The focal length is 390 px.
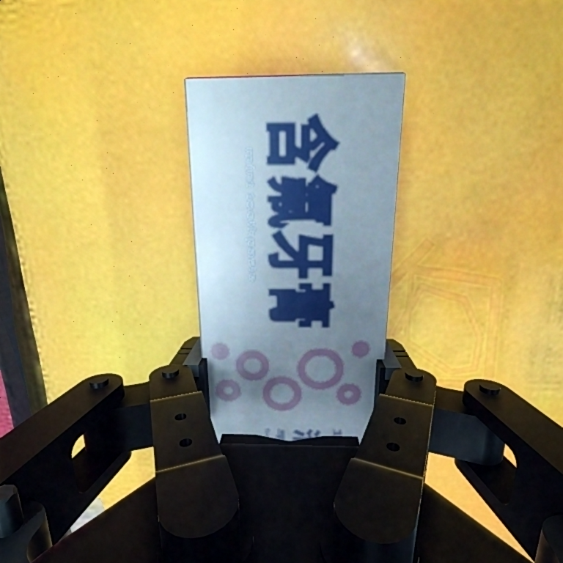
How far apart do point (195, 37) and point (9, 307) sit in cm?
13.7

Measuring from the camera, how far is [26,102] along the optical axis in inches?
5.87

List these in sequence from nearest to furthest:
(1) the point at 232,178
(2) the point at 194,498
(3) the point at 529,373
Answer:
(2) the point at 194,498 < (1) the point at 232,178 < (3) the point at 529,373

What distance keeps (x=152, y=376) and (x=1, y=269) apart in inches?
4.12

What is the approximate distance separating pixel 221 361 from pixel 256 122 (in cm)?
7.3

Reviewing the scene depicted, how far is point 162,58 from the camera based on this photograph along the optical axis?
0.143 meters

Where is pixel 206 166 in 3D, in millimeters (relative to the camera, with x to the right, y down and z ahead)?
(-21, -32, 109)

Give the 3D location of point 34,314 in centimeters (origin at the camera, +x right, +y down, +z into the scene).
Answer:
(-10.9, 1.4, 17.2)

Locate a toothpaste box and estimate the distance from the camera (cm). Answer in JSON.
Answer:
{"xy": [319, 296], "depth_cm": 11.9}

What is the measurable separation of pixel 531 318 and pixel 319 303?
105 mm

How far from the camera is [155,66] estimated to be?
5.68 inches

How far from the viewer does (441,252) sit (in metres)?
0.159

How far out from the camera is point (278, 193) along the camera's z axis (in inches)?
4.37

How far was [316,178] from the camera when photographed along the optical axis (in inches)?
4.32

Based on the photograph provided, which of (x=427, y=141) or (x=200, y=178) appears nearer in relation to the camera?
(x=200, y=178)

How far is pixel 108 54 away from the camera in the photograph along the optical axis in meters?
0.144

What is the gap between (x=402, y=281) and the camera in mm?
162

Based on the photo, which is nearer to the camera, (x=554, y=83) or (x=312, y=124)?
(x=312, y=124)
